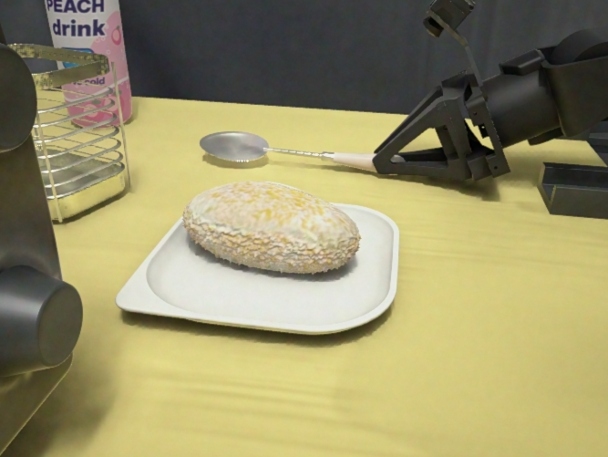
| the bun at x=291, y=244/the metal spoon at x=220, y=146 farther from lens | The metal spoon. |
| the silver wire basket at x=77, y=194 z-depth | 393 millimeters. |
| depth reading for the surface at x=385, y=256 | 342 millimeters. |
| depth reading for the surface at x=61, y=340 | 188 millimeters. |
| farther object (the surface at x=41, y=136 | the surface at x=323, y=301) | The surface at x=41, y=136. |
